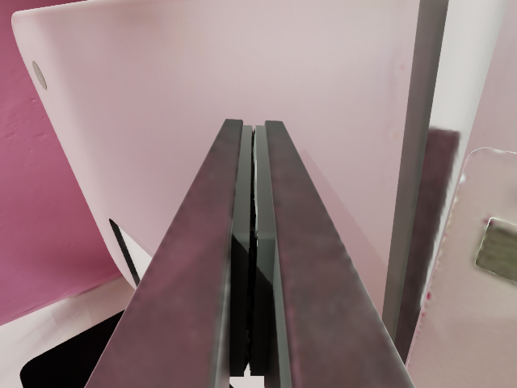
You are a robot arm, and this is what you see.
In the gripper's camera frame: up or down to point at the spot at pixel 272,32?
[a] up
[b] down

a

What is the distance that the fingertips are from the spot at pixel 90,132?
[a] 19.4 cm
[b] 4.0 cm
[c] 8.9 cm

a

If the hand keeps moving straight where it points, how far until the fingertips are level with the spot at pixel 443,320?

0.8 cm.

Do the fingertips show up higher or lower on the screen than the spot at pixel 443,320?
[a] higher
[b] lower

a

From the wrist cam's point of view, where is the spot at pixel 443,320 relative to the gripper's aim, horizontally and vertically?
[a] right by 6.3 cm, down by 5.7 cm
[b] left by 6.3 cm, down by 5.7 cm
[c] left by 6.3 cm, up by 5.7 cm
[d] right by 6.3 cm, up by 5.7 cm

a

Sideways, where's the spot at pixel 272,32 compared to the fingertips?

Right by 0.5 cm.

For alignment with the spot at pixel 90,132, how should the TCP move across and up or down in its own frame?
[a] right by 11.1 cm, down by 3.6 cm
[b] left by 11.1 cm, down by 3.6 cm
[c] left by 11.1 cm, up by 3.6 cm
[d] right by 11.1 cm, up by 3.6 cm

b

